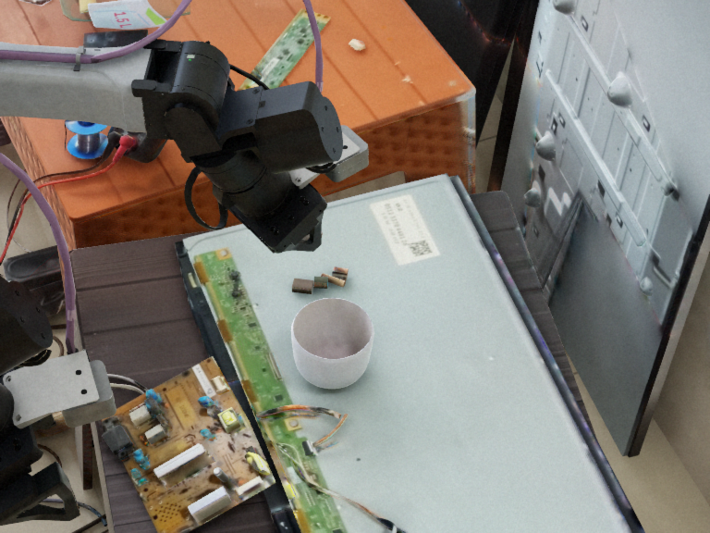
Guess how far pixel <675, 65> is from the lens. Approx. 1.96 m.
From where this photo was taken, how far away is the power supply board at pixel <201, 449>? Approx. 1.80 m.
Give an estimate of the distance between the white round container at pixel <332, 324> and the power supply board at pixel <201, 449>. Approx. 0.20 m.
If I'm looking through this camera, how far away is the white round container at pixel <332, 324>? Approx. 1.91 m.
